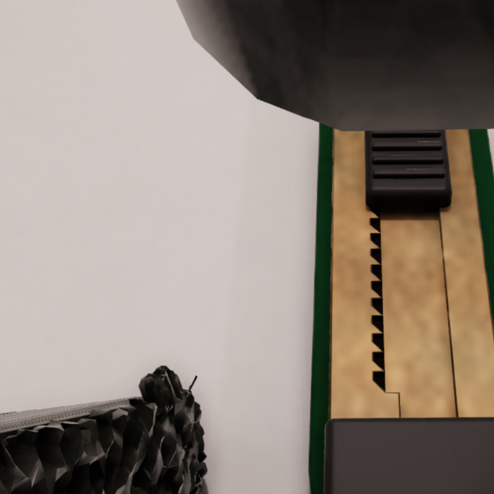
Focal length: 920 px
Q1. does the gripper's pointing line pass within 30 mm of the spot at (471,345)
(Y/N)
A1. Y

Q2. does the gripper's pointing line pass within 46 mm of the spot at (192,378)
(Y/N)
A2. Y

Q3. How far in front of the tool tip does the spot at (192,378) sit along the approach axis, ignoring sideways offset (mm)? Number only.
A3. 15

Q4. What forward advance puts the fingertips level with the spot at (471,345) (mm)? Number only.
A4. 6

